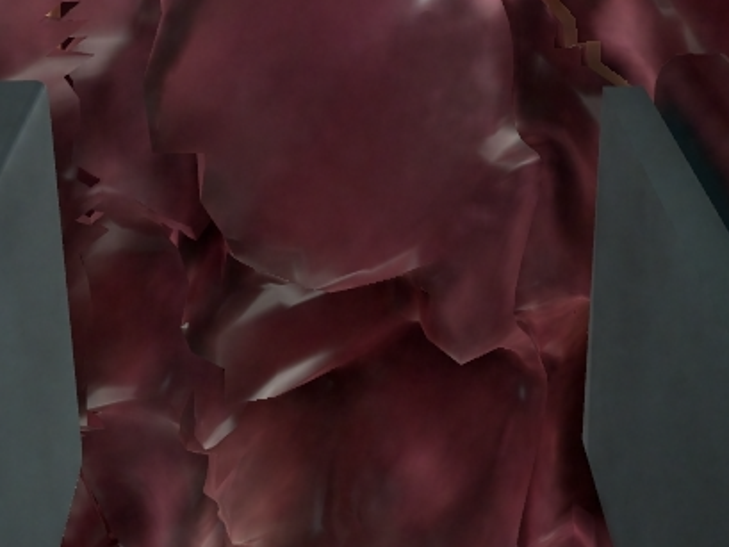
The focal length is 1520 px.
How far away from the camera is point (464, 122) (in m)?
0.095

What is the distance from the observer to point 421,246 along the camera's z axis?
96 millimetres

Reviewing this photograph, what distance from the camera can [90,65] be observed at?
8.8 centimetres

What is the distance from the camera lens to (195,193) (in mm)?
91

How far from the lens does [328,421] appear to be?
0.106 meters

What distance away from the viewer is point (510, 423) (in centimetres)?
11.2

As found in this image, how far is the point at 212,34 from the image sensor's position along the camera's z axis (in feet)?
0.277

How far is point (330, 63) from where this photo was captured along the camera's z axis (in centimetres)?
8.8

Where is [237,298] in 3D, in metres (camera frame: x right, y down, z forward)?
(-0.007, 0.001, 0.089)

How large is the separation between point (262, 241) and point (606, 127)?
2.1 cm

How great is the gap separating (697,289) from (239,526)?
0.170ft

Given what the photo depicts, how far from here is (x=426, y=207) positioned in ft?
0.312

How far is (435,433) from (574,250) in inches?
0.65

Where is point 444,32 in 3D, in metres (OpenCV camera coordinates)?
(0.005, -0.015, 0.093)

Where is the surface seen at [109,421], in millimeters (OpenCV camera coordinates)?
(-17, 10, 101)
